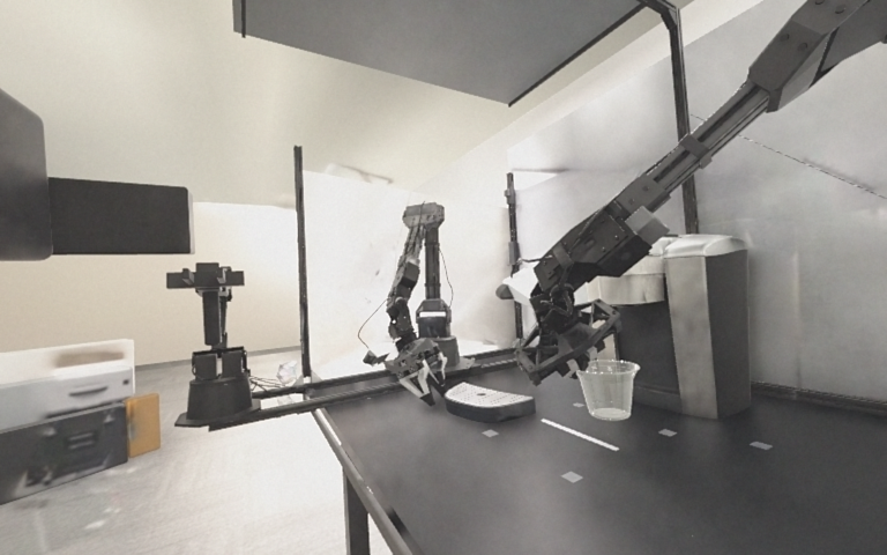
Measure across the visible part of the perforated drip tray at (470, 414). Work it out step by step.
Real size ≈ 16.9 cm
Opposite edges: (445, 406), (534, 413)
Apparent size = √((534 - 445)² + (413 - 406)²) = 89 px
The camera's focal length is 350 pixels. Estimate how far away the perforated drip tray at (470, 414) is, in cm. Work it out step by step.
Distance from the camera = focal length × real size / apparent size = 350 × 16.9 / 89 = 66.5 cm
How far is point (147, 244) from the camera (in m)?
0.120
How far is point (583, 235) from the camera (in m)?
0.375
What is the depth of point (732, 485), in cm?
40.2
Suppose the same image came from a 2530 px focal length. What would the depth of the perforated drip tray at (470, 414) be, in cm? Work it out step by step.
Distance from the camera = focal length × real size / apparent size = 2530 × 16.9 / 89 = 480.4 cm
